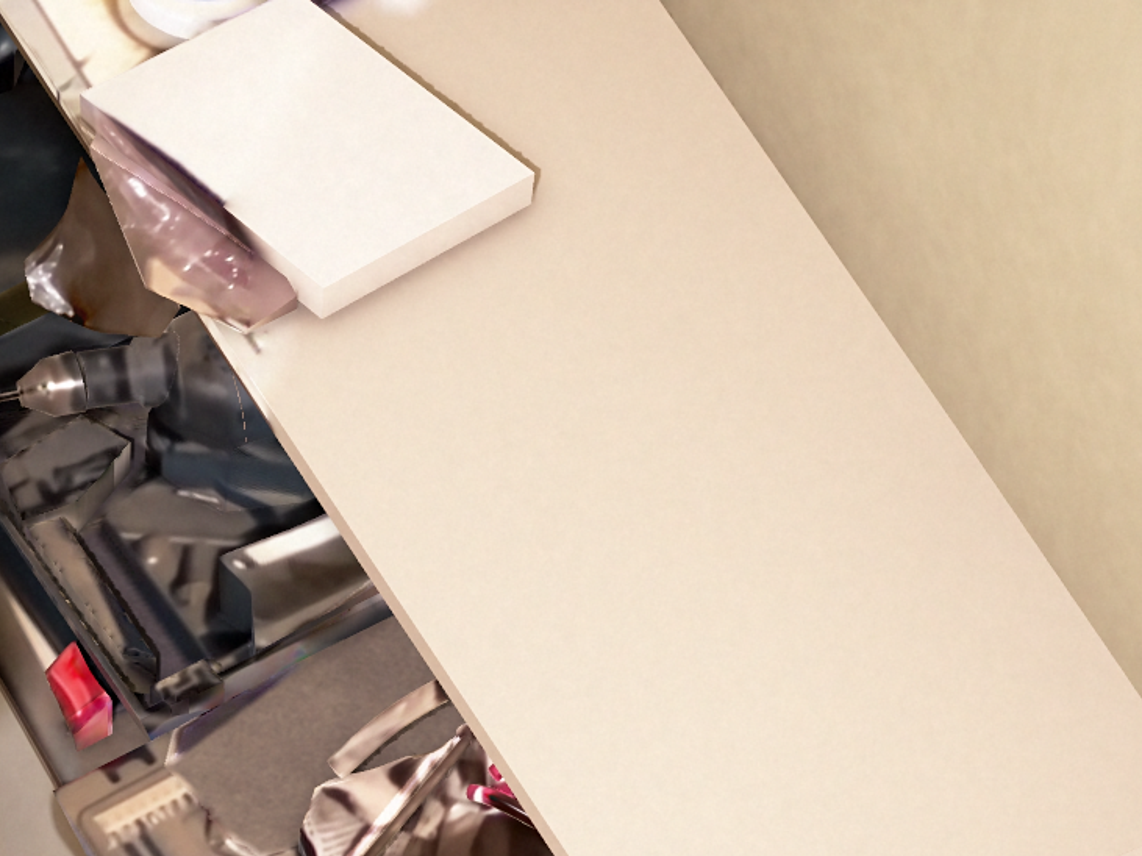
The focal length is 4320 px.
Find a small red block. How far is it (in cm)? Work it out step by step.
Position in the image: (82, 706)
Endpoints: (63, 651), (99, 740)
Size in pixels = sqrt((99 - 63)^2 + (740 - 651)^2) = 96 px
Physical size ≈ 5.6 cm
Depth = focal length * physical size / size in pixels = 4320 * 5.6 / 96 = 252.0 cm
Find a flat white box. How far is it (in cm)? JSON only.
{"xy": [252, 122], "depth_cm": 217.0}
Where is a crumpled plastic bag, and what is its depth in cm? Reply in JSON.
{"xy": [122, 239], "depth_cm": 217.9}
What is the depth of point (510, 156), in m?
2.175
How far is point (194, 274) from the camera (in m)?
2.137
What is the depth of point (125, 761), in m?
2.478
